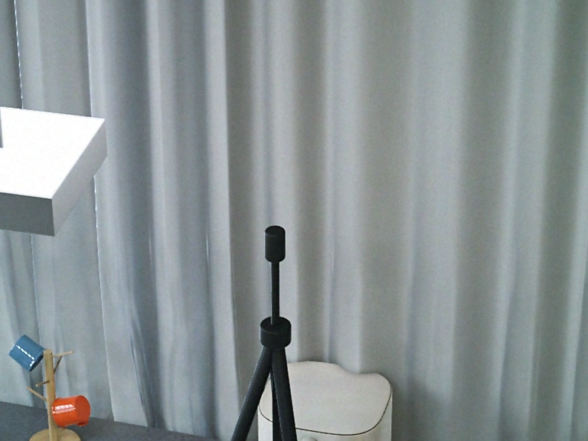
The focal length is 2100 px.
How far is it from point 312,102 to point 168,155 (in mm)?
378

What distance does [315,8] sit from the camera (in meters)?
4.544

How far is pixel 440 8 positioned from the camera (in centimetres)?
443.9

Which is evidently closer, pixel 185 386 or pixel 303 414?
pixel 303 414

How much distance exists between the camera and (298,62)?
4.587m

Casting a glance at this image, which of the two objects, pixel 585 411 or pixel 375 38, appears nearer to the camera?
pixel 375 38

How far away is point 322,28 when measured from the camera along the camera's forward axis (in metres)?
4.576

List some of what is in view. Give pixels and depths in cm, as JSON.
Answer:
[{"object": "wooden cup tree", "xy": [58, 435], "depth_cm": 521.2}, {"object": "orange cup", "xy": [80, 414], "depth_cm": 507.7}, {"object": "tripod", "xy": [279, 372], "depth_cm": 447.2}, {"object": "blue cup", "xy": [25, 347], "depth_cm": 504.1}]

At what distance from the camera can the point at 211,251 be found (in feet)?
16.262

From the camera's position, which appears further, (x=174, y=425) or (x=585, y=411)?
(x=174, y=425)

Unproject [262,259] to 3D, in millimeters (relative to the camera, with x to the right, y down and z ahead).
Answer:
(-73, 91, 4953)

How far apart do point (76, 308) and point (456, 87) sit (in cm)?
119.8

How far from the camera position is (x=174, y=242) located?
492.6cm

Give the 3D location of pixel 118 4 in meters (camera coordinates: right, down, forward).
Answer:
(-0.390, -0.478, 4.657)

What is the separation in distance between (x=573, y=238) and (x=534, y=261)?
0.334 ft

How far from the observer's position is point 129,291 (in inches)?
198.66

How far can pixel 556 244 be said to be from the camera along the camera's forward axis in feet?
15.277

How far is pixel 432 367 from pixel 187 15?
1007mm
